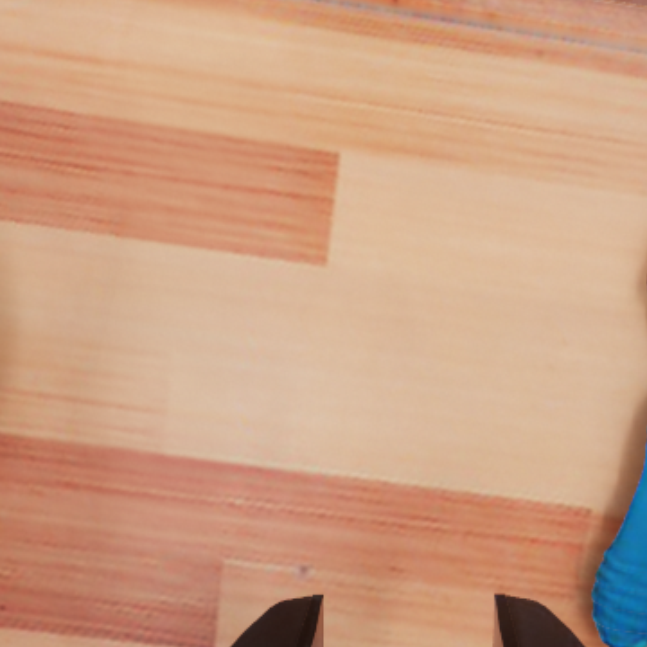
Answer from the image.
Point column 257, row 638 is at a depth of six inches.
The distance between the lens and point column 277, row 576 is nine inches.
The actual distance between point column 263, row 326 and point column 257, row 638 is close to four inches.
